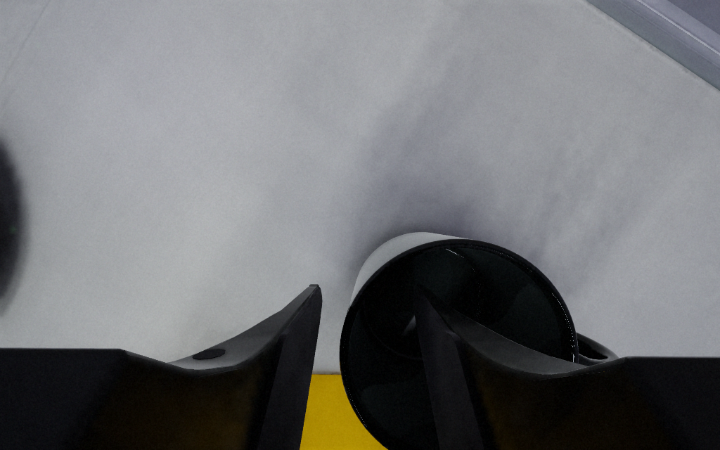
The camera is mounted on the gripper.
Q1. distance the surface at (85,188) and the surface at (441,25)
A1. About 259 millimeters

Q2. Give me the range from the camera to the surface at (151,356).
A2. About 206 millimeters

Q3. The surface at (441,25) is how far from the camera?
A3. About 195 millimeters

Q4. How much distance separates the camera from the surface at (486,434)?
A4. About 66 millimeters

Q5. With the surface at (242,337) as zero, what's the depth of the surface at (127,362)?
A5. About -49 millimeters

